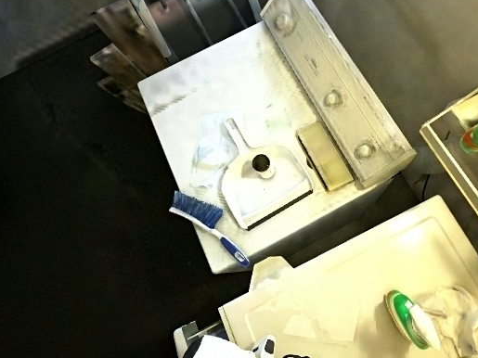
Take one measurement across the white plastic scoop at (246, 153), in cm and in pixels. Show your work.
Actual span ~ 33.6 cm
Edge pixels: (225, 119), (281, 211)
Span in the image = sqrt((281 - 225)**2 + (211 - 119)**2) = 108 px
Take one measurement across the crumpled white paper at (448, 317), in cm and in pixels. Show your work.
Actual span ~ 13.5 cm
Edge pixels: (440, 340), (461, 286)
Span in the image = sqrt((461 - 440)**2 + (340 - 286)**2) = 58 px
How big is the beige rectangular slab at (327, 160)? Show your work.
Actual span ~ 21.8 cm
Edge pixels: (307, 125), (341, 185)
Span in the image = sqrt((341 - 307)**2 + (185 - 125)**2) = 69 px
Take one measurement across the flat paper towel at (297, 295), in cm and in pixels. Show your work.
Actual span ~ 28.1 cm
Edge pixels: (250, 283), (358, 311)
Span in the image = sqrt((358 - 250)**2 + (311 - 283)**2) = 112 px
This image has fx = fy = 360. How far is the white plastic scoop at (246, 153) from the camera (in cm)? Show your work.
Distance = focal length * actual span / span in the image = 360 * 33.6 / 108 = 112.0 cm
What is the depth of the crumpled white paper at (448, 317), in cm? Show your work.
Distance = focal length * actual span / span in the image = 360 * 13.5 / 58 = 83.8 cm
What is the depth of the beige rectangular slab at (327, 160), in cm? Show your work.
Distance = focal length * actual span / span in the image = 360 * 21.8 / 69 = 113.7 cm
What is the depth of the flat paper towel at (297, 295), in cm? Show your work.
Distance = focal length * actual span / span in the image = 360 * 28.1 / 112 = 90.3 cm
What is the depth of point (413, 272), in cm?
91.3
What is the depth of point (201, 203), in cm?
106.9
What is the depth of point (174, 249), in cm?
201.1
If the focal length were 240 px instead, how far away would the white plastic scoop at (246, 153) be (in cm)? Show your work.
Distance = focal length * actual span / span in the image = 240 * 33.6 / 108 = 74.7 cm
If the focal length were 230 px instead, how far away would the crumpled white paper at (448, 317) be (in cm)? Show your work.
Distance = focal length * actual span / span in the image = 230 * 13.5 / 58 = 53.5 cm
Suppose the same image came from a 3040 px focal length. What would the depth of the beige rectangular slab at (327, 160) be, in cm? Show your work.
Distance = focal length * actual span / span in the image = 3040 * 21.8 / 69 = 960.5 cm
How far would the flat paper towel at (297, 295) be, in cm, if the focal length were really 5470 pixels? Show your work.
Distance = focal length * actual span / span in the image = 5470 * 28.1 / 112 = 1372.4 cm
